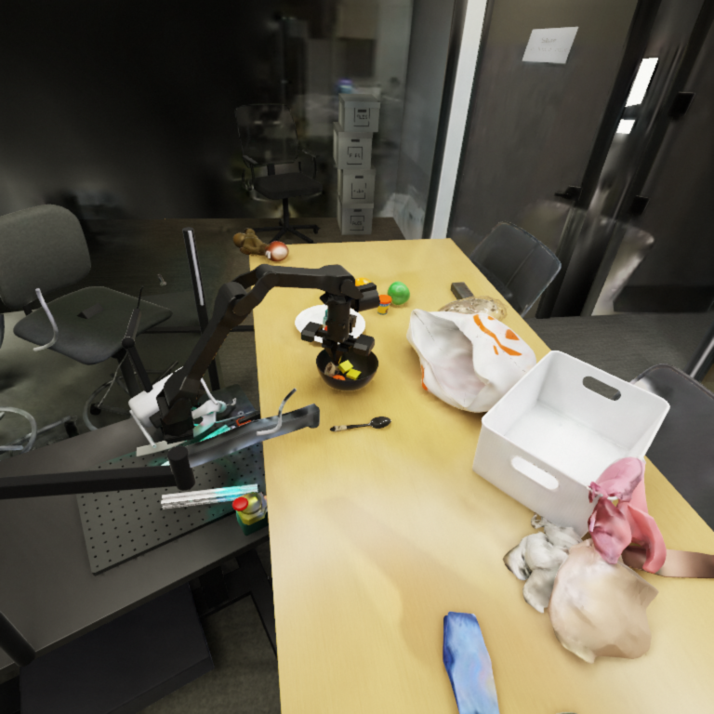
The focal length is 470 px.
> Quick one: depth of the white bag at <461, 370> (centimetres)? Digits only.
134.8
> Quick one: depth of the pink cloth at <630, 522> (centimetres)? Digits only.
89.1
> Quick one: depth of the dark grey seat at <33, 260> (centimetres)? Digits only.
194.5
